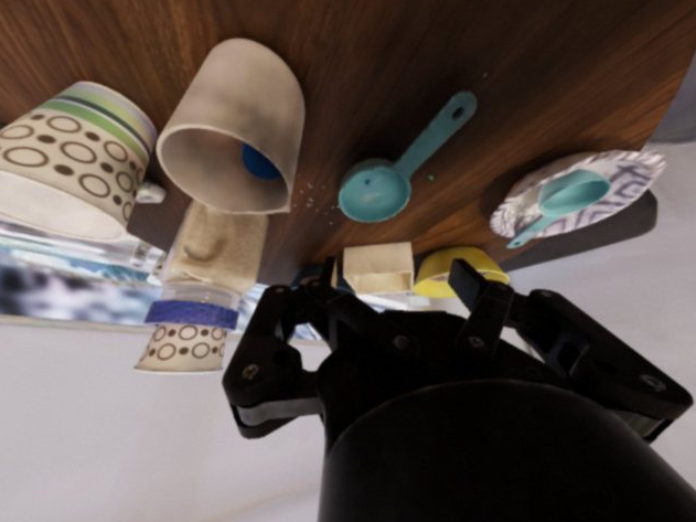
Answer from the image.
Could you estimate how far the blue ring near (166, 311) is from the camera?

Around 24.0 cm

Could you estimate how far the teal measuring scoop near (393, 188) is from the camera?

Around 26.7 cm

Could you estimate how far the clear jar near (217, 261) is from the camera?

Around 26.6 cm

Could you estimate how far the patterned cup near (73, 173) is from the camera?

Around 15.0 cm

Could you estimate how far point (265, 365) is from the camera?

Around 7.0 cm

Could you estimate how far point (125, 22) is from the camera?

Around 15.1 cm

